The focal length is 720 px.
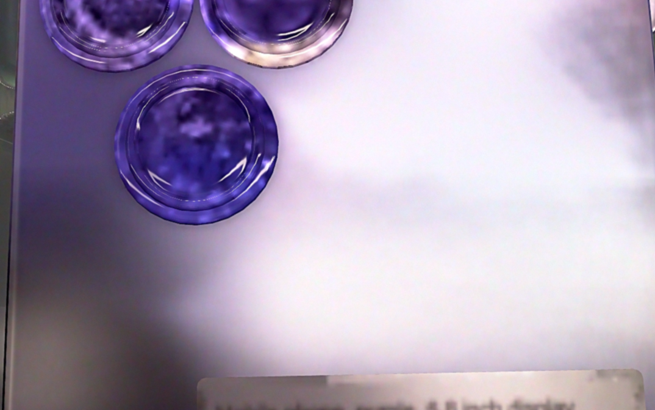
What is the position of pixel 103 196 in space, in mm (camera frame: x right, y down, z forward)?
(-26, -1, 84)

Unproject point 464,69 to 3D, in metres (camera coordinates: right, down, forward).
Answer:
(0.017, -0.016, 0.088)

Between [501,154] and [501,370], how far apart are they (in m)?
0.025

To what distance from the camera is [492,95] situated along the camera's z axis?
0.087m

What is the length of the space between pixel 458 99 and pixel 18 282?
0.056 m

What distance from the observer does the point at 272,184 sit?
0.085 metres

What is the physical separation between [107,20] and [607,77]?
2.38 inches

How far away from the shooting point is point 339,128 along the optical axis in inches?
3.40

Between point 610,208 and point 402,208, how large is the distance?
24mm

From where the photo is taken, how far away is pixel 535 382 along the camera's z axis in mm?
82

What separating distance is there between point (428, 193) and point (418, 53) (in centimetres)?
1.7

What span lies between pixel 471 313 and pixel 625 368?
0.018 metres

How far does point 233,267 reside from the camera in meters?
0.083

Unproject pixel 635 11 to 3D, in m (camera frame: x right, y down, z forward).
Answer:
(0.038, -0.024, 0.089)

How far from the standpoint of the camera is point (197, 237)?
0.275ft

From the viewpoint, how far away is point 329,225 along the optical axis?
8.4 cm

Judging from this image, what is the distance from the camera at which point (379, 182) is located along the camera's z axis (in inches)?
3.36

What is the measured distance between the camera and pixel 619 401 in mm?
81
